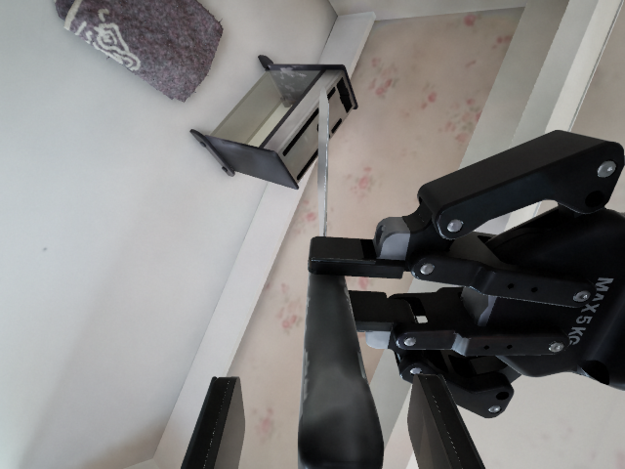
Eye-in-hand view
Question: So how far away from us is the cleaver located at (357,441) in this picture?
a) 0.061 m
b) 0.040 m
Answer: a)

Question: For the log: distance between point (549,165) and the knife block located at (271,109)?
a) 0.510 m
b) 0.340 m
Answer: a)

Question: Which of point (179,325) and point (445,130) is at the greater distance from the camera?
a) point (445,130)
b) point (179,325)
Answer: b)

